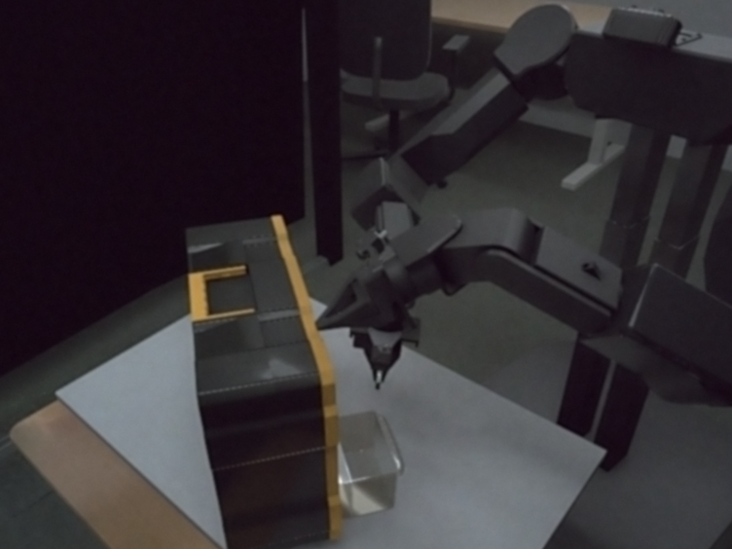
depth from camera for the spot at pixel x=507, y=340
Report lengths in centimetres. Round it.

218 centimeters

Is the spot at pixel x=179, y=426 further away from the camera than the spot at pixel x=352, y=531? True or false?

true

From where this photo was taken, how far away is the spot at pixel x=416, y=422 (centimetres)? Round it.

104 centimeters

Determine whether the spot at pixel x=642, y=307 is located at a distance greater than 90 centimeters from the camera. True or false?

false

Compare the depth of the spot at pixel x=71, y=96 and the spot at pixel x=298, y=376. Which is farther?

the spot at pixel x=71, y=96

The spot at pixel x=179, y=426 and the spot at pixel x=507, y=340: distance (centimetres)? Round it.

140 centimeters

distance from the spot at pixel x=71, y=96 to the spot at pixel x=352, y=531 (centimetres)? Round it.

143 centimeters

